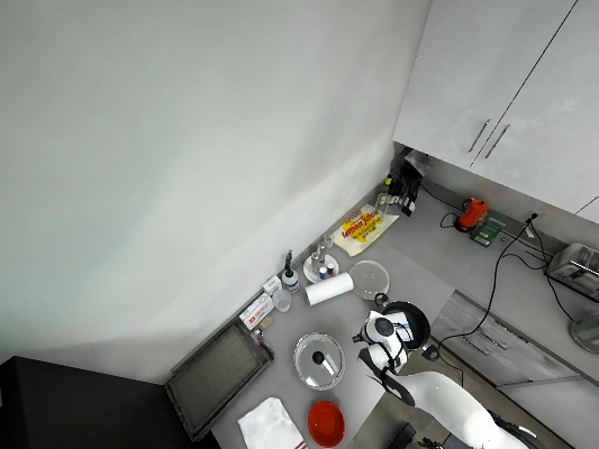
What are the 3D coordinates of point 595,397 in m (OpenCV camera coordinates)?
(1.515, 0.897, 1.368)

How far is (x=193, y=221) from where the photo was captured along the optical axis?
790 millimetres

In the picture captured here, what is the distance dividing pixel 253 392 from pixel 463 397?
96.3 centimetres

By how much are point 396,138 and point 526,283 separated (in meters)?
1.157

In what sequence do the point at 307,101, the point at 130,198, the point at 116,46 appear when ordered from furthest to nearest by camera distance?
the point at 307,101, the point at 130,198, the point at 116,46

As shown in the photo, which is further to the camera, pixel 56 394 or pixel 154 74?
pixel 56 394

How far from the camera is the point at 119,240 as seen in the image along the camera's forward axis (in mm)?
634

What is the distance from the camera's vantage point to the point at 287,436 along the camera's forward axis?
111.8cm

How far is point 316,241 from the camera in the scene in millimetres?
1648

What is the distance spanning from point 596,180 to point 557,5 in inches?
27.53

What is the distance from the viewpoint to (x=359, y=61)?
0.966 metres

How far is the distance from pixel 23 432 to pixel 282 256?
109.2 cm

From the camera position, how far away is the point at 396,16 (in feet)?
3.225

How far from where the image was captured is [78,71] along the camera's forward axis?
40.8 centimetres

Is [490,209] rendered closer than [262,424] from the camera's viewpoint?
No

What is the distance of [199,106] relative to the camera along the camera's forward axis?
0.600m

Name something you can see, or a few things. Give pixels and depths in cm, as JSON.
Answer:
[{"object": "orange-red appliance", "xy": [469, 217], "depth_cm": 168.7}, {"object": "shallow rectangular tray", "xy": [223, 374], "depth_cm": 122.8}, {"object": "glass lid", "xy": [319, 362], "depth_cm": 120.4}, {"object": "black pot", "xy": [420, 332], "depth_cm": 136.0}, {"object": "toaster", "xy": [592, 280], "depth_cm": 139.7}]

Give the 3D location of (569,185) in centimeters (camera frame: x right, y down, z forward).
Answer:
(119.8, -17.3, 117.8)
